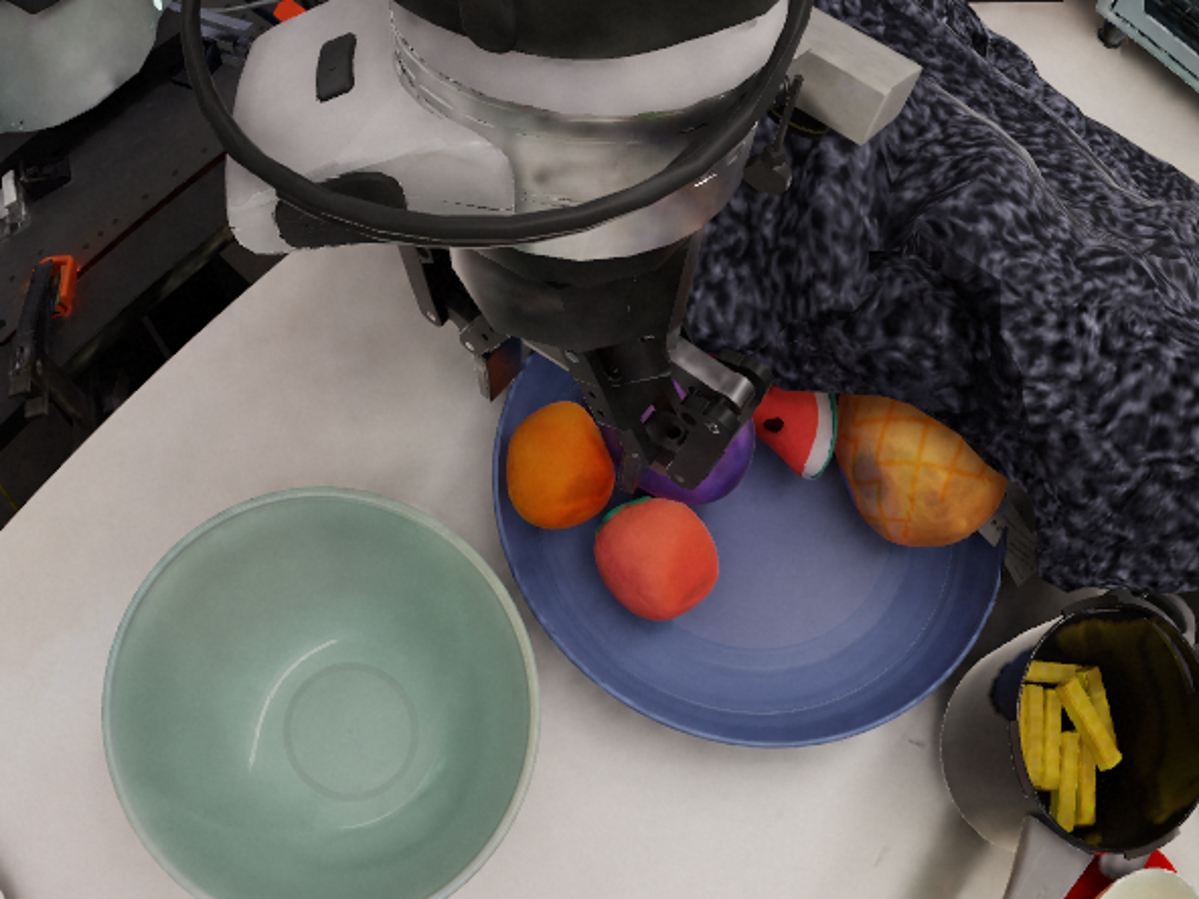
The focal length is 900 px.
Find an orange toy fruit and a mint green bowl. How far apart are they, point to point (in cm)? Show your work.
Orange toy fruit: pixel (574, 488), depth ~ 38.4 cm
Mint green bowl: pixel (377, 642), depth ~ 38.0 cm
Difference in the image plane ~ 11.1 cm
Depth difference = 38.4 - 38.0 = 0.4 cm
Straight-line distance = sqrt(difference in the image plane**2 + depth difference**2) = sqrt(11.1**2 + 0.4**2) = 11.1 cm
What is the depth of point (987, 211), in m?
0.315
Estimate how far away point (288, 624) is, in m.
0.369
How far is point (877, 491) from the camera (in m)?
0.397
